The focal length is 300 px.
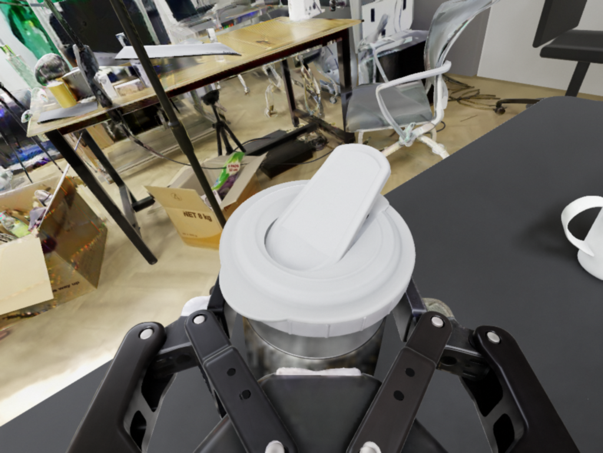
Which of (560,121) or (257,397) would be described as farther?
(560,121)

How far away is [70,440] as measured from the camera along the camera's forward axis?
33.8 cm

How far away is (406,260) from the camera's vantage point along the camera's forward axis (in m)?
0.123

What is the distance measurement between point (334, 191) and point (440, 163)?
543mm

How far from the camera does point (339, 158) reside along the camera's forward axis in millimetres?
138

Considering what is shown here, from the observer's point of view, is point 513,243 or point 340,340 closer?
point 340,340

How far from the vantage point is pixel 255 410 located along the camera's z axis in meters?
0.086

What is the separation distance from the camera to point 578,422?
0.891 feet

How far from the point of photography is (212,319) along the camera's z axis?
0.118m

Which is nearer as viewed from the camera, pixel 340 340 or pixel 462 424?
pixel 340 340

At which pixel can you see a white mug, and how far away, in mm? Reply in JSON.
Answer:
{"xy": [587, 260], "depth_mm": 369}

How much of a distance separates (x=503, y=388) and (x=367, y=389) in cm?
4.6

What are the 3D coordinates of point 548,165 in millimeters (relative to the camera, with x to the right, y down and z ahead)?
(442, -109, 532)

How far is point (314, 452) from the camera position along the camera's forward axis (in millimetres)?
83

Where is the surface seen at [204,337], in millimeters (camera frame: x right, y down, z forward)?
(-36, 41, 111)

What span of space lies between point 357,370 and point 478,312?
1.077 feet

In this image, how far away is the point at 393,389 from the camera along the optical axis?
9.1 cm

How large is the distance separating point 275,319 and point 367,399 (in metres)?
0.039
